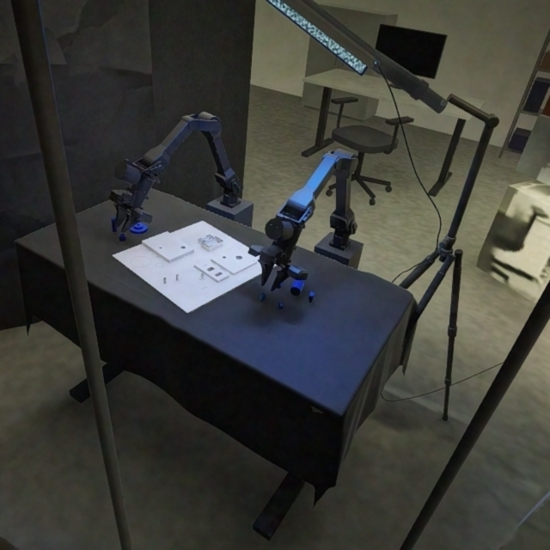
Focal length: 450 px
Measured from the camera, the light stand seen at (405, 80) is 113cm away.
Measured from the camera, the white task board seen at (186, 253) is 150cm away.
The white task board seen at (186, 253) and the light stand seen at (405, 80) are 83cm apart.
The camera sees pixel (27, 20) at a depth of 27cm.
The actual distance between pixel (131, 433) and pixel (325, 363) is close to 101cm.
Weighing pixel (390, 542) against pixel (325, 363) for camera distance, the nearer is pixel (325, 363).
